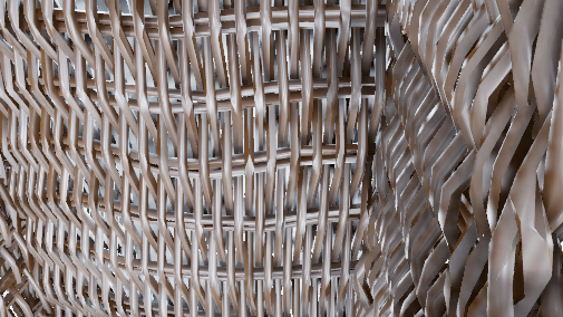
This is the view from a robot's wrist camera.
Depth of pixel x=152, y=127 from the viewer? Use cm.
Approximately 16.2 centimeters.
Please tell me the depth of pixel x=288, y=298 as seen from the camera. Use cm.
It's 19.3 centimeters away.
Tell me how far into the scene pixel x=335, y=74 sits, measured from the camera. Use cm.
Roughly 15.2 centimeters.
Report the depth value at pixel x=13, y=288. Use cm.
21.6 centimeters.
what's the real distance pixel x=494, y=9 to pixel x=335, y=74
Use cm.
About 7.4 centimeters apart.
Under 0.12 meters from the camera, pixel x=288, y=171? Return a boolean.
False
